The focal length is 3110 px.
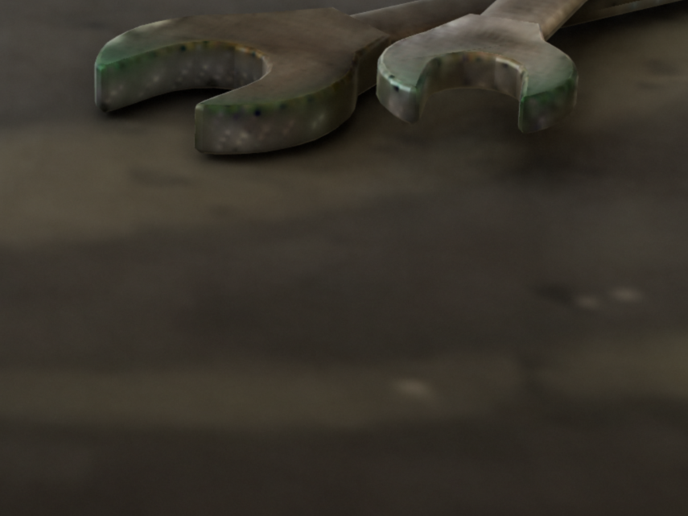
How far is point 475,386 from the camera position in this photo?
36.2 cm

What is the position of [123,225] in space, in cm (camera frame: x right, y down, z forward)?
(-2.8, -0.4, 39.9)

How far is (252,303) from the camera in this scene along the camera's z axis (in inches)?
14.95

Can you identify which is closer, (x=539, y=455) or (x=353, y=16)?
(x=539, y=455)

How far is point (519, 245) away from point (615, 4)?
0.262 feet

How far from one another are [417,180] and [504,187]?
0.46 inches

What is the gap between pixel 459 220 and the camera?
1.326 ft

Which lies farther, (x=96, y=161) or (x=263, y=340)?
(x=96, y=161)

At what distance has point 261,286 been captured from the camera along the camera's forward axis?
384mm

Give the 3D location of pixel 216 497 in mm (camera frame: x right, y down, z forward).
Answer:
(-14, 26, 336)

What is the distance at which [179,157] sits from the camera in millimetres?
420

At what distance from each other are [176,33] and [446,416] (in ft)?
0.346

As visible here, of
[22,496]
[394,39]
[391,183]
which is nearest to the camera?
[22,496]

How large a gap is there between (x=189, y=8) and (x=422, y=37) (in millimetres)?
56

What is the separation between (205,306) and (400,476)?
4.7 centimetres

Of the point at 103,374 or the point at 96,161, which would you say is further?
the point at 96,161

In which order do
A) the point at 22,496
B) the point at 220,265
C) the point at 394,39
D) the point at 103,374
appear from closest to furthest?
the point at 22,496, the point at 103,374, the point at 220,265, the point at 394,39

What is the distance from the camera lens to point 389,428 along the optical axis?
352 mm

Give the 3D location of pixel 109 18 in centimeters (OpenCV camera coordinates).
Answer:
(-3.5, -3.6, 46.7)

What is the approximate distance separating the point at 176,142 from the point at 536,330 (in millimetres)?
71

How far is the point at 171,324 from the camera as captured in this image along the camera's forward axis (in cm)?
37.4

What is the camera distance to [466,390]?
361 mm

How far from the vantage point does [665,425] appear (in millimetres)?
355
